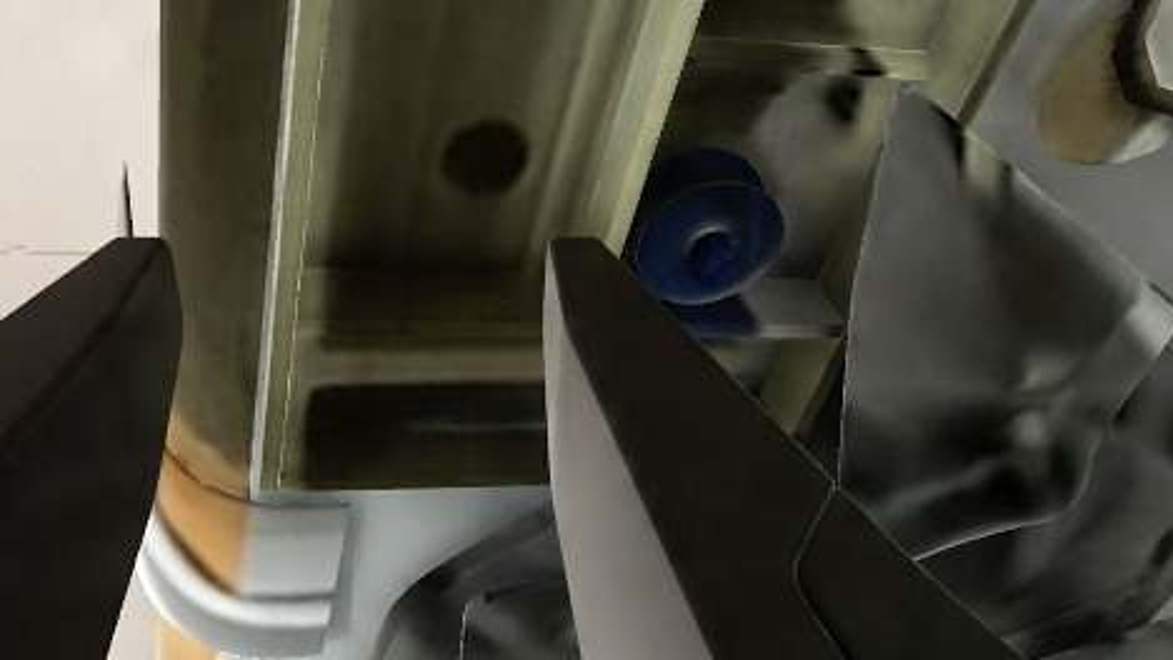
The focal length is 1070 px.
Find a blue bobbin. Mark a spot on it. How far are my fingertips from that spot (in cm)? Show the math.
Where the fingertips would meet: at (362, 288), depth ≈ 9.2 cm
Blue bobbin: at (711, 206), depth ≈ 14.4 cm
Ahead = object depth − fingertip depth = 14.4 − 9.2 = 5.2 cm
Right of the fingertips ≈ 4.2 cm
Down from the fingertips ≈ -0.8 cm
Distance = √(ahead² + right² + down²) = √(5.2² + 4.2² + (-0.8)²) = 6.7 cm
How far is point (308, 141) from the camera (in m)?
0.12
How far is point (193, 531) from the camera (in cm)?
19.1
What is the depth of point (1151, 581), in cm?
20.1
